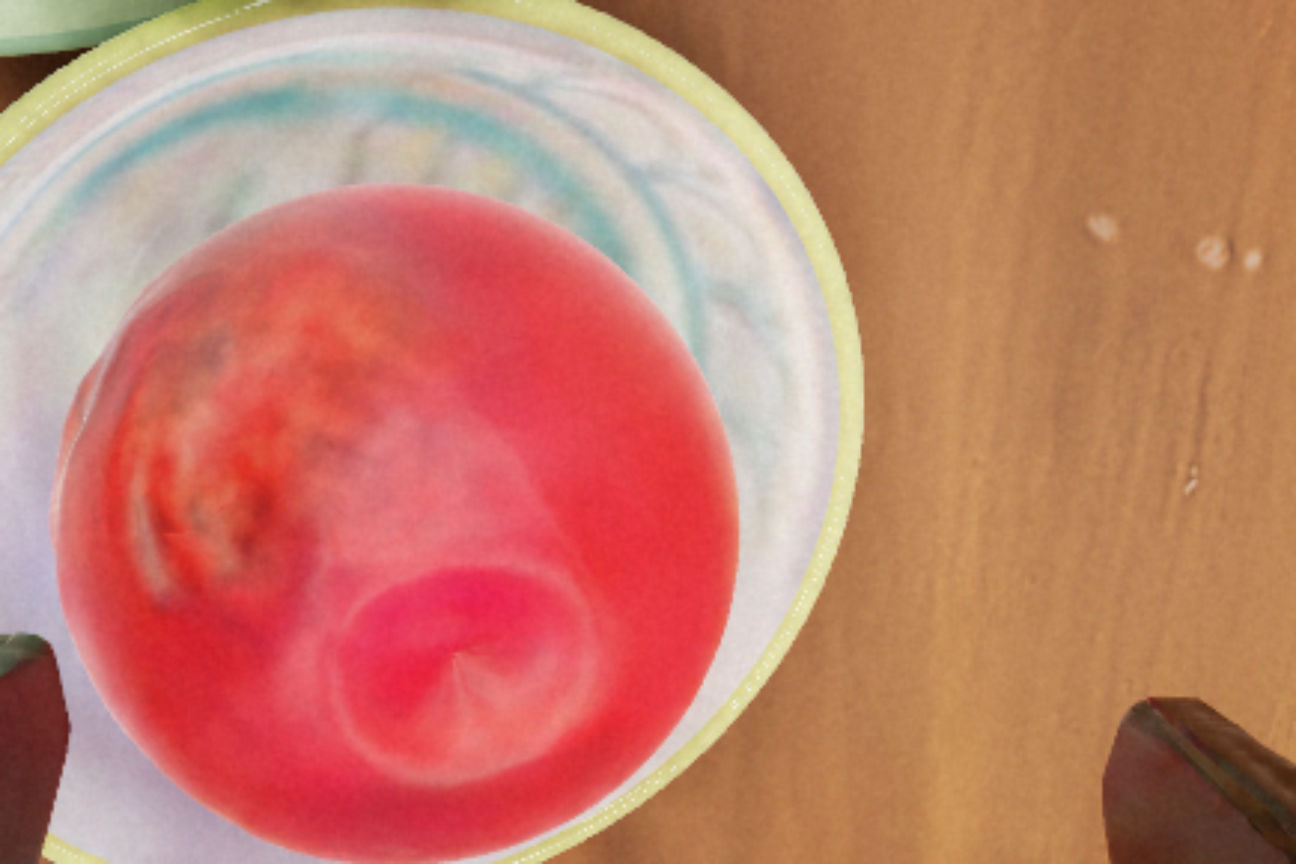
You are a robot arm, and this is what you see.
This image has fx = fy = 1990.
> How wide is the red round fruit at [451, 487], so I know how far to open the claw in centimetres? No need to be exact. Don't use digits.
Seven centimetres.
